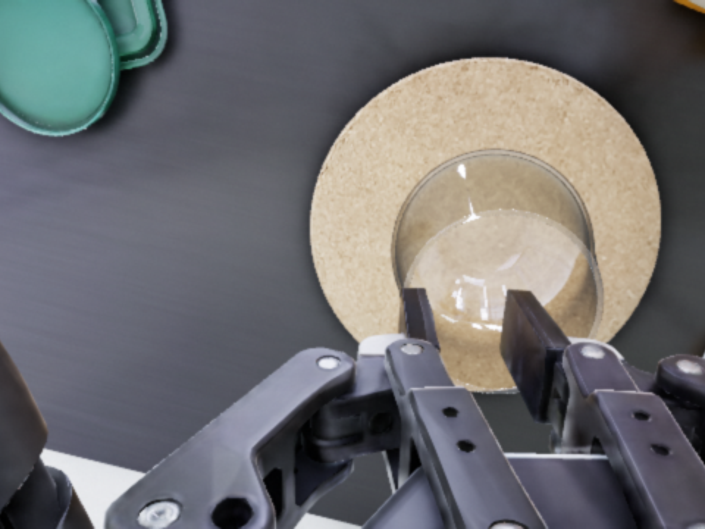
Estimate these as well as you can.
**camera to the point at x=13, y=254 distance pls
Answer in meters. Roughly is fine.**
It's roughly 0.37 m from the lens.

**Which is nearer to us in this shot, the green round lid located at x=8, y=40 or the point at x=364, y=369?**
The point at x=364, y=369 sits closer.

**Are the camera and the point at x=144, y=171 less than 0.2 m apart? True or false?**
false

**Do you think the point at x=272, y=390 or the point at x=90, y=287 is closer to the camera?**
The point at x=272, y=390 is nearer.

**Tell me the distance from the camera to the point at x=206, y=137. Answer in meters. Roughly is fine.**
I'd say 0.32 m.

